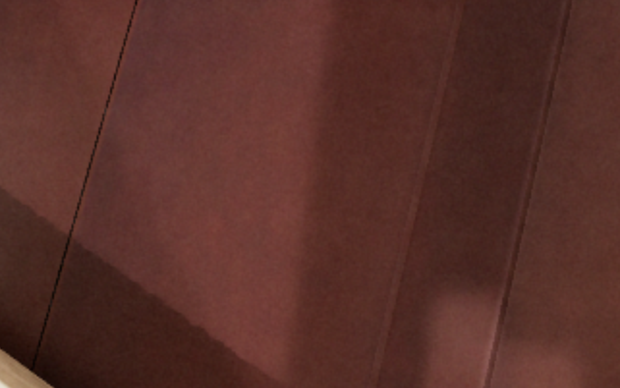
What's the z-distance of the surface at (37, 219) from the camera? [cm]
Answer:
Roughly 18.8 cm.
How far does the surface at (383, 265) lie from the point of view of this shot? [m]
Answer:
Approximately 0.174 m.
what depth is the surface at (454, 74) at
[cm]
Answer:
17.9 cm or so.
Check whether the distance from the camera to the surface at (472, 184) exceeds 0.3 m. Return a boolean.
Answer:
False
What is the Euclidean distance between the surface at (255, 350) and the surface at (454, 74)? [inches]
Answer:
My estimate is 2.1 in.
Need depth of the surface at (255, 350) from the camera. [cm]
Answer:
About 17.5 cm from the camera.
